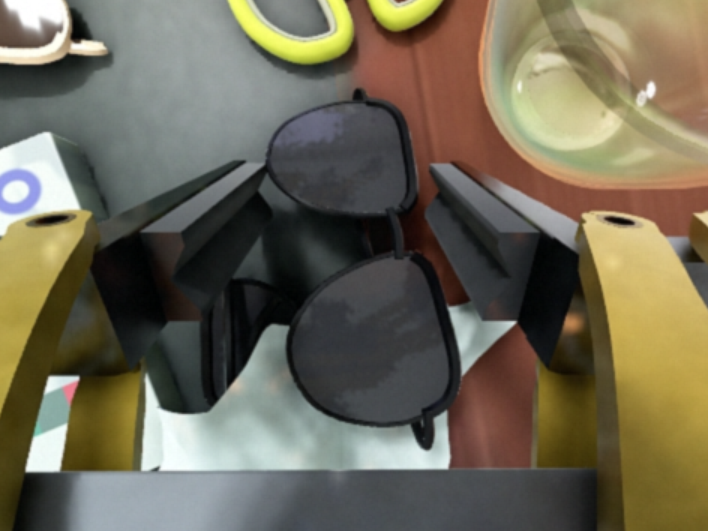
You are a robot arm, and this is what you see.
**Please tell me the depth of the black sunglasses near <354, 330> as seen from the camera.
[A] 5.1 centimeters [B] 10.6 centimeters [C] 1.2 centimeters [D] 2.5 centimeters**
[B] 10.6 centimeters

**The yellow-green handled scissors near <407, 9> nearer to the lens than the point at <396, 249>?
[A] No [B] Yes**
[A] No

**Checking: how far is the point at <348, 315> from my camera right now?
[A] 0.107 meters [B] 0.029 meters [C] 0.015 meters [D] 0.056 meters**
[A] 0.107 meters

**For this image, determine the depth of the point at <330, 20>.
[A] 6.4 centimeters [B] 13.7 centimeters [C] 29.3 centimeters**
[B] 13.7 centimeters

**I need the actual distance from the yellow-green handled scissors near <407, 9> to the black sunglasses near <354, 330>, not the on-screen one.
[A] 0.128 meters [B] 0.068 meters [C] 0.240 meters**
[A] 0.128 meters

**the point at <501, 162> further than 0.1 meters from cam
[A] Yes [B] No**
[A] Yes

